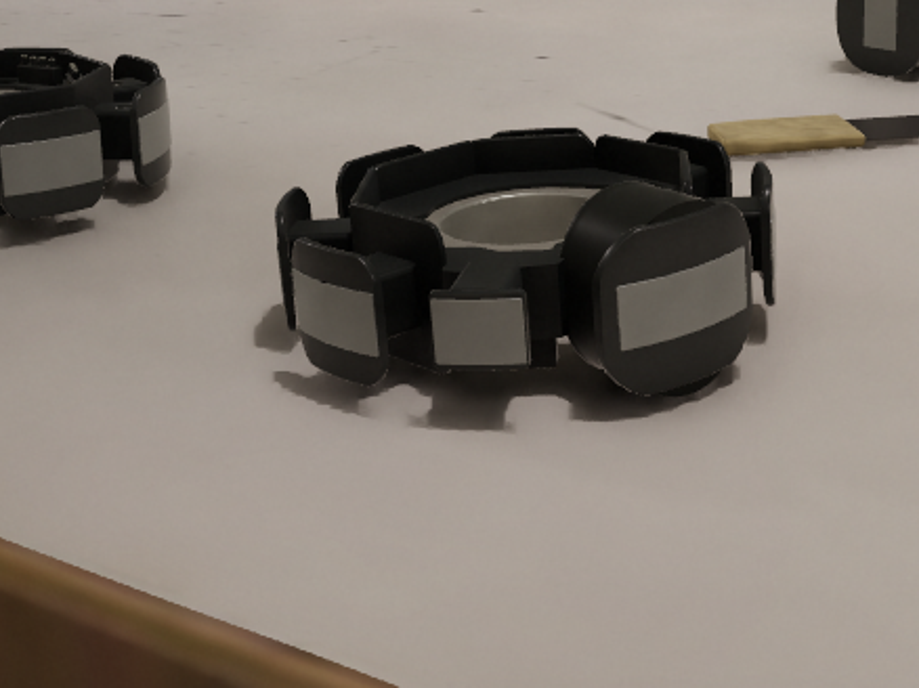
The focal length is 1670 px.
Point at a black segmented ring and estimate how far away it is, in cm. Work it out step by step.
Position in the image: (416, 284)
Endpoints: (277, 253), (776, 266)
Size in pixels = sqrt((776 - 277)**2 + (266 - 253)**2) = 499 px
True size ~ 8.2 cm
Distance = focal length * true size / size in pixels = 1670 * 8.2 / 499 = 27.4 cm
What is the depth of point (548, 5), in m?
0.56
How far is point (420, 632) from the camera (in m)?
0.20
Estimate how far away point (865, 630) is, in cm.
19.9
